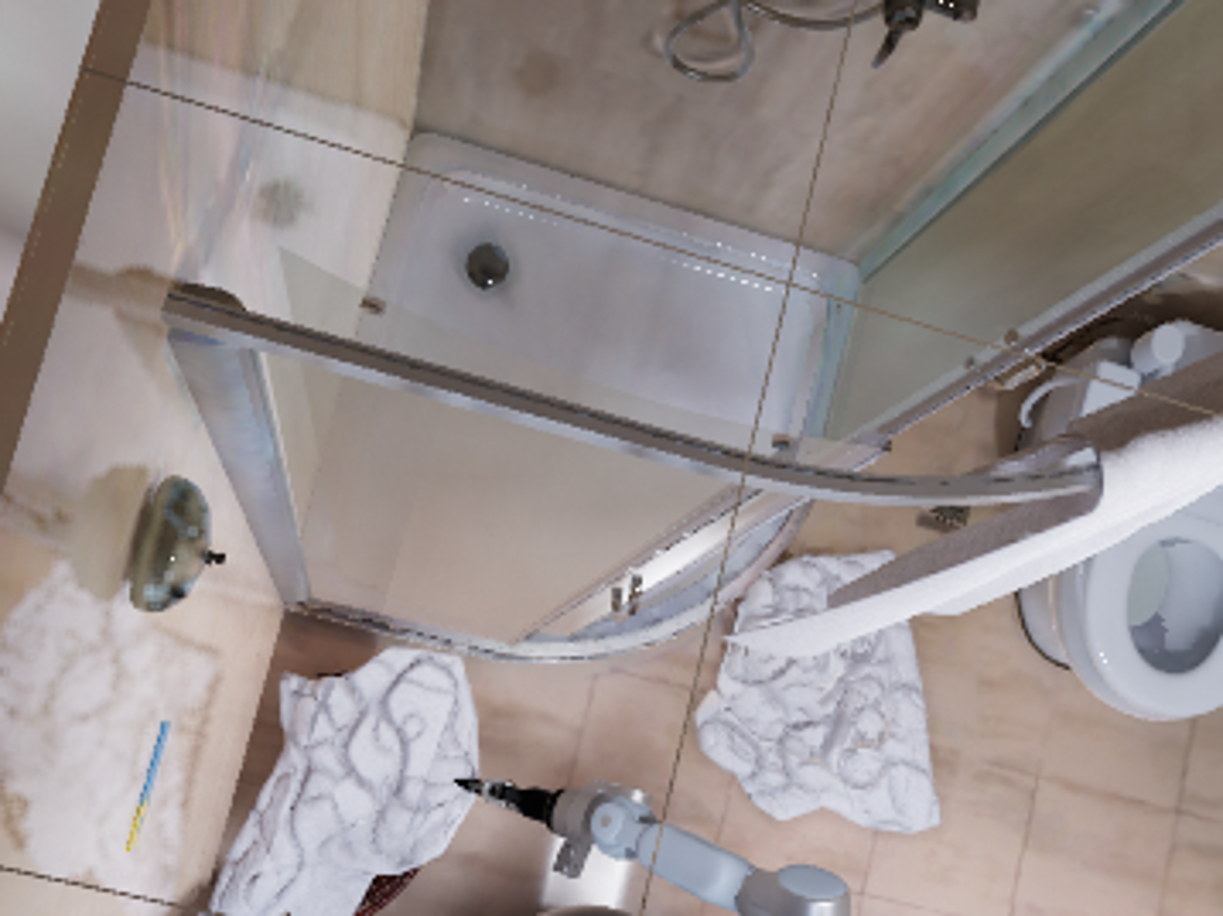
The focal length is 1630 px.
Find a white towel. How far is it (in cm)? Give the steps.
Pixel: (302, 849)
Edges: (270, 773), (454, 832)
Size in the image = sqrt((454 - 270)**2 + (832 - 773)**2) = 193 px
Real size ~ 30.0 cm
Depth = focal length * real size / size in the image = 1630 * 30.0 / 193 = 253.4 cm
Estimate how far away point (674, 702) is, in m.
3.102
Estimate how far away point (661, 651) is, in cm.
310.6
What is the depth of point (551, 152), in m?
2.933
